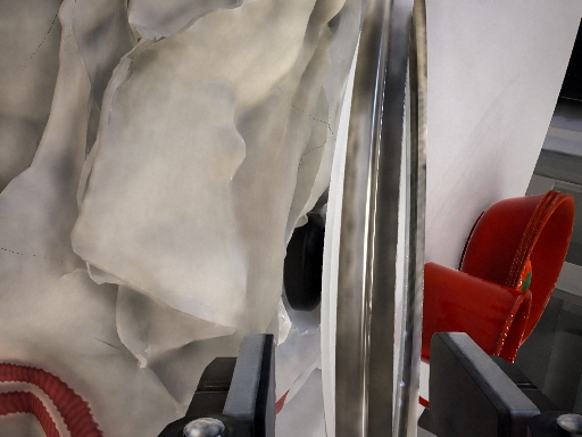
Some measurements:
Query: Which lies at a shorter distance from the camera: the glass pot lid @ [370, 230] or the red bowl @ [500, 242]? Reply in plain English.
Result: Weighing the glass pot lid @ [370, 230] against the red bowl @ [500, 242] for camera distance, the nearer is the glass pot lid.
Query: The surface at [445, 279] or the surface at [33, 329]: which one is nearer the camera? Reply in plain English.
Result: Of the surface at [33, 329] and the surface at [445, 279], the one nearer the lens is the surface at [33, 329].
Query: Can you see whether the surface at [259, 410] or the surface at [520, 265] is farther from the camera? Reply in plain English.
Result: Of the surface at [259, 410] and the surface at [520, 265], the one with the larger depth is the surface at [520, 265].
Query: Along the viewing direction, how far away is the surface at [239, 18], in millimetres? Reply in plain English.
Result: Measured from the camera, the surface at [239, 18] is 117 millimetres away.
